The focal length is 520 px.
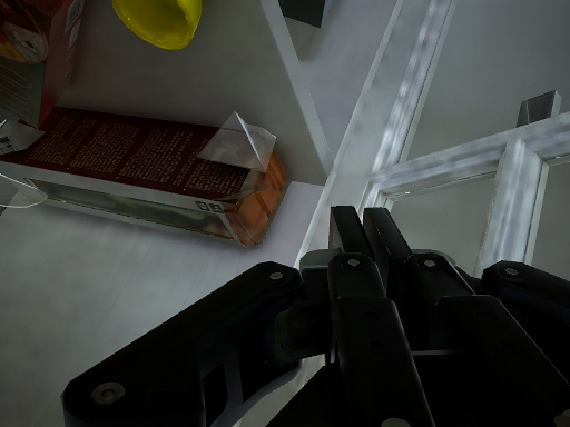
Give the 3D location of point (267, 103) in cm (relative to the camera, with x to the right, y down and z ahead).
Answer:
(-1.4, -9.2, 43.9)

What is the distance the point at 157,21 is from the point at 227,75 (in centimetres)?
7.3

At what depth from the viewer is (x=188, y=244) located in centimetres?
53.7

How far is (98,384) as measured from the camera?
86 mm

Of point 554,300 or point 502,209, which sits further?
point 502,209

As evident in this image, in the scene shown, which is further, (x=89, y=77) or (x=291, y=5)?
(x=291, y=5)

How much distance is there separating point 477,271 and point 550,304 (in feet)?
0.627

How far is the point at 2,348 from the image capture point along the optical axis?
534 mm

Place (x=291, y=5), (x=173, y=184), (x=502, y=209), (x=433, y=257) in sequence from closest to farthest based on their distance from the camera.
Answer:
1. (x=433, y=257)
2. (x=502, y=209)
3. (x=173, y=184)
4. (x=291, y=5)

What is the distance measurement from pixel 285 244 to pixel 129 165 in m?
0.167

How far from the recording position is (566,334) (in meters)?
0.120

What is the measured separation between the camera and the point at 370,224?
0.522 ft

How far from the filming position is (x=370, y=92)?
524 millimetres

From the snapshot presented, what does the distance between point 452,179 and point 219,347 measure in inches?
12.29

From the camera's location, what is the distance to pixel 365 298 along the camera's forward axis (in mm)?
104

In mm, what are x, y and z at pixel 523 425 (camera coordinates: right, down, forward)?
(34, 31, 75)

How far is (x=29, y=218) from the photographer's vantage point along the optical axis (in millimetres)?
623
